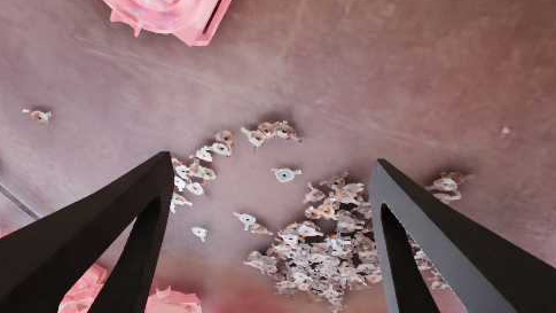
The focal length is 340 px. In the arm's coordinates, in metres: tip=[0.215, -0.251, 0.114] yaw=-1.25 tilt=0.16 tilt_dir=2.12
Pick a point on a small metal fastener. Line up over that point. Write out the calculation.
Small metal fastener: pixel (307, 195)
Where the gripper would land: (290, 101)
Gap right in the picture: about 0.012 m
Gap up in the picture: about -0.057 m
Picture right, in the arm's axes = (cos(yaw), sin(yaw)) = (cos(-1.25), sin(-1.25)) = (0.315, -0.949)
Picture up, in the arm's axes = (-sin(yaw), cos(yaw)) = (0.949, 0.315)
Move = gap right * picture right + gap up * picture up = 0.012 * (0.315, -0.949) + (-0.057) * (0.949, 0.315) = (-0.050, -0.029) m
New position = tip + move = (0.215, -0.251) + (-0.050, -0.029) = (0.165, -0.280) m
Distance to move = sqrt((-0.050)^2 + (-0.029)^2) = 0.058 m
Already lined up (within 0.02 m)? 0.058 >= 0.02, so no
